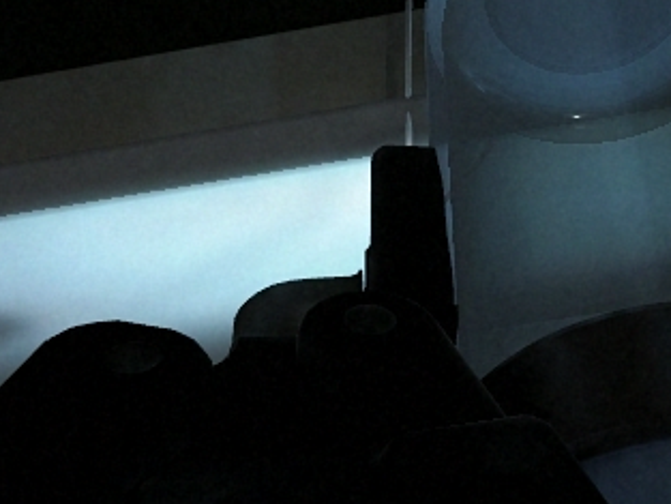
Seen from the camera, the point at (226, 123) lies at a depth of 390 millimeters.
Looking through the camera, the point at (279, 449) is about 117 millimeters away.
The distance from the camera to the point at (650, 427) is 116 millimeters.
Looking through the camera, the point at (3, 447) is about 106 millimeters away.
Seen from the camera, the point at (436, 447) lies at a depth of 97 millimeters.
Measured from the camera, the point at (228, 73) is 404 millimeters away.
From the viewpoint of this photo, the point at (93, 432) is 108 millimeters away.
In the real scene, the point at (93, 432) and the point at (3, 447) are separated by 6 millimeters, point to point.
